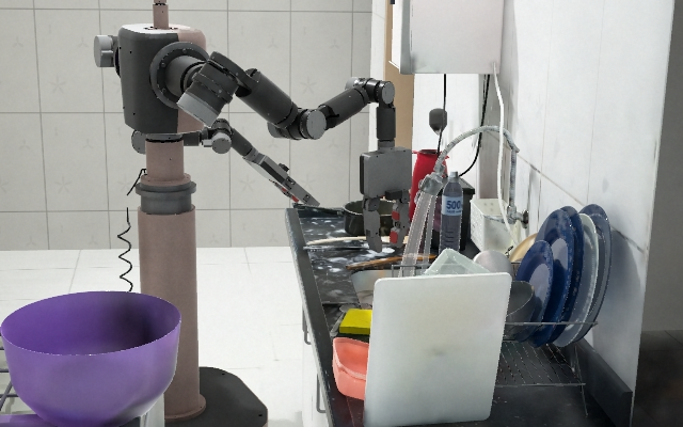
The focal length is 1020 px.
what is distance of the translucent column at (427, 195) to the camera Close to 2.35 metres.
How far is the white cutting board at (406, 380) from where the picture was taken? Around 1.73 metres.
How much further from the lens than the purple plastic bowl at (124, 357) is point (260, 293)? Around 3.03 metres deeper.
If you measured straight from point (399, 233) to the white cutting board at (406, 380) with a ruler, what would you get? They're about 1.02 metres apart.
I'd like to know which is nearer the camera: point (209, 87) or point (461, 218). Closer: point (209, 87)
